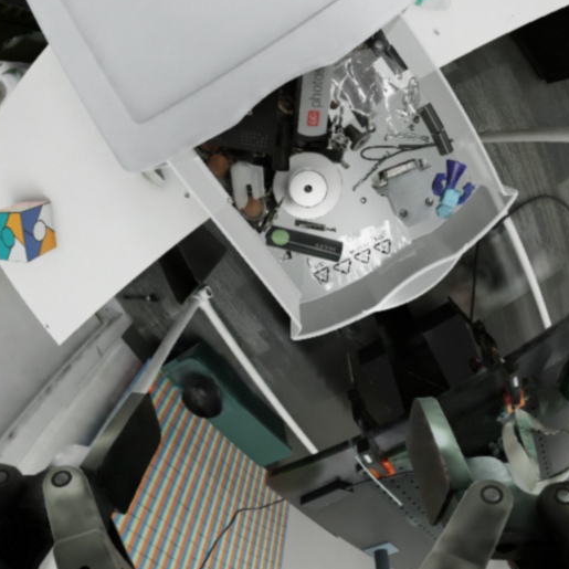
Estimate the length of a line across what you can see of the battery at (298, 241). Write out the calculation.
True size ≈ 5.0 cm
Endpoints: (265, 234), (342, 252)
Size in pixels = √((342 - 265)² + (252 - 234)²) = 79 px
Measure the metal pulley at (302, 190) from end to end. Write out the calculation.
True size ≈ 4.3 cm
Endpoints: (284, 210), (332, 161)
Size in pixels = √((332 - 284)² + (210 - 161)²) = 69 px
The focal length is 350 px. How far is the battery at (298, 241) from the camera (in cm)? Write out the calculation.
Distance from the camera = focal length × true size / size in pixels = 350 × 5.0 / 79 = 22.2 cm
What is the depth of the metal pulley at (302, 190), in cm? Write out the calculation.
Distance from the camera = focal length × true size / size in pixels = 350 × 4.3 / 69 = 21.8 cm
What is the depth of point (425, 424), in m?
0.089
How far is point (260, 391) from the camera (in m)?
1.398
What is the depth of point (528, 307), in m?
1.253
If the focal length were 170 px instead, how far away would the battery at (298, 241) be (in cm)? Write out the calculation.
Distance from the camera = focal length × true size / size in pixels = 170 × 5.0 / 79 = 10.8 cm
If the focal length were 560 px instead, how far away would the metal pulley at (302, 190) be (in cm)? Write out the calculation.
Distance from the camera = focal length × true size / size in pixels = 560 × 4.3 / 69 = 34.9 cm
